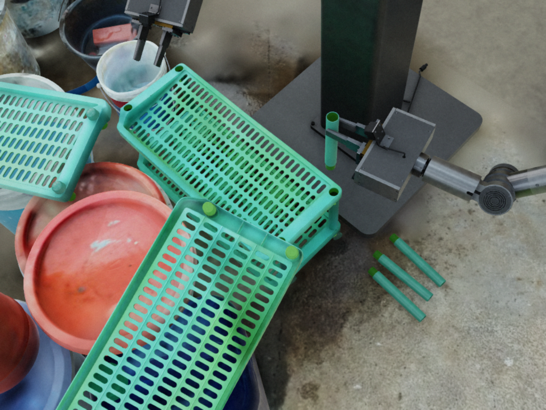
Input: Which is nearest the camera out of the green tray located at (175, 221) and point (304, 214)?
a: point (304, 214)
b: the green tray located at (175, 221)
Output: b
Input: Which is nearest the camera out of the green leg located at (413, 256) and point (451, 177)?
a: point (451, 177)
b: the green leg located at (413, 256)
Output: a
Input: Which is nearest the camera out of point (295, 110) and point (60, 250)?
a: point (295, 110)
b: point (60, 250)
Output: b
